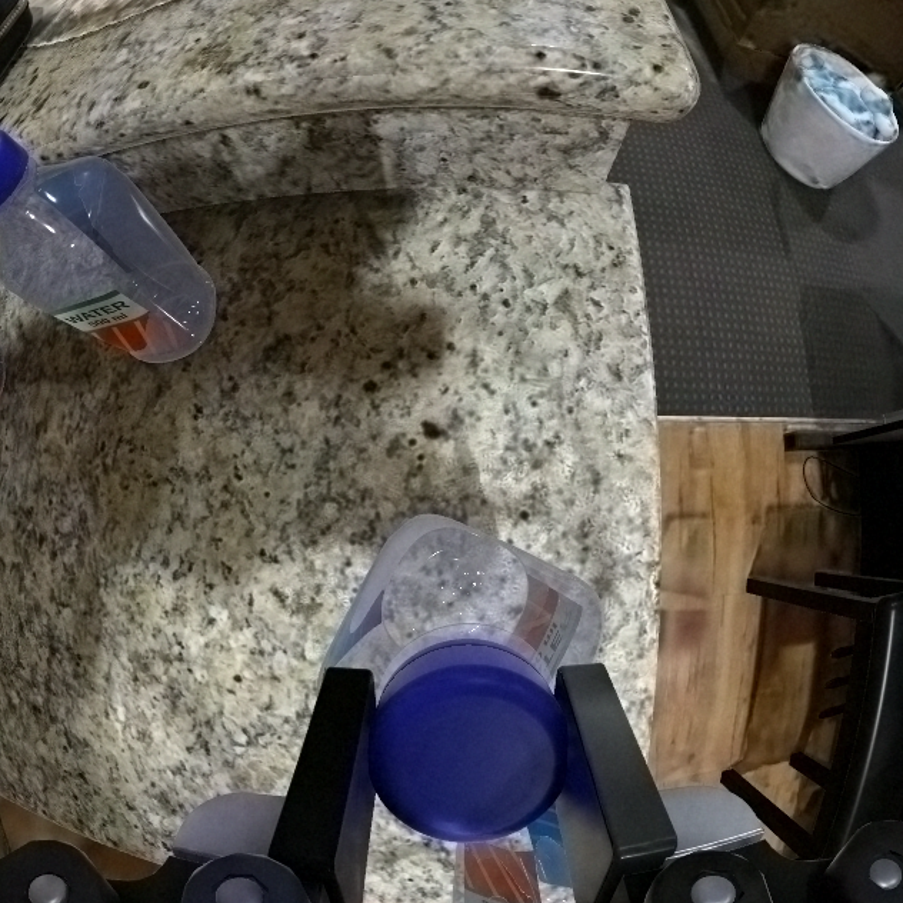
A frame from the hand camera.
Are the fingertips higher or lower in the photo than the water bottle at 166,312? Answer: Lower
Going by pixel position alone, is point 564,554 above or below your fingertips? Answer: Above
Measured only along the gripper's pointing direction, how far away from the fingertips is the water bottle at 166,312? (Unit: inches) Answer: Approx. 6.7 inches
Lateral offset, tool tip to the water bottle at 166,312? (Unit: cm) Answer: Left by 14.6 centimetres
